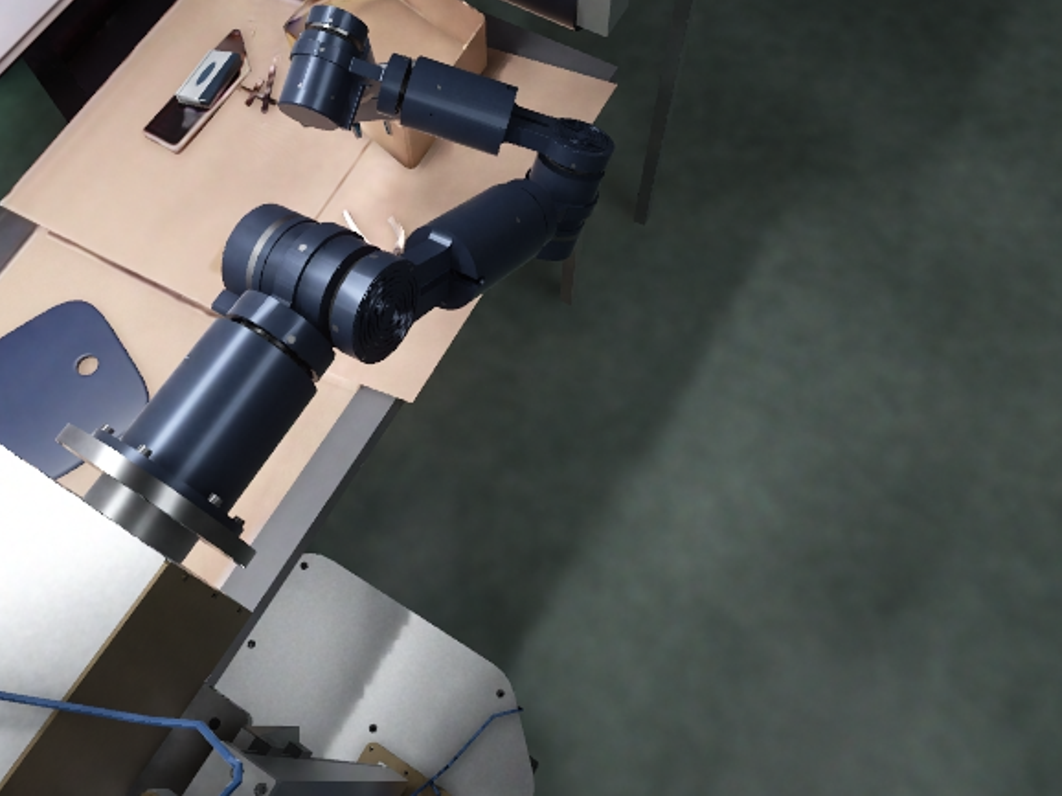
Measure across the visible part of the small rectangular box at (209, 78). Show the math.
Real size ≈ 10.8 cm
Endpoints: (190, 104), (230, 51)
Apparent size = √((230 − 190)² + (104 − 51)²) = 66 px
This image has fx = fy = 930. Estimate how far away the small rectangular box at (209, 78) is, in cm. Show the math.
Distance = focal length × real size ÷ apparent size = 930 × 10.8 ÷ 66 = 152.2 cm
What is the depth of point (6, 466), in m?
0.636
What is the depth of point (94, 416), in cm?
123.9
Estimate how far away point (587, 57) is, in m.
1.468
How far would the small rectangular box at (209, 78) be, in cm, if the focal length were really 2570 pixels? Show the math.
Distance = focal length × real size ÷ apparent size = 2570 × 10.8 ÷ 66 = 420.5 cm
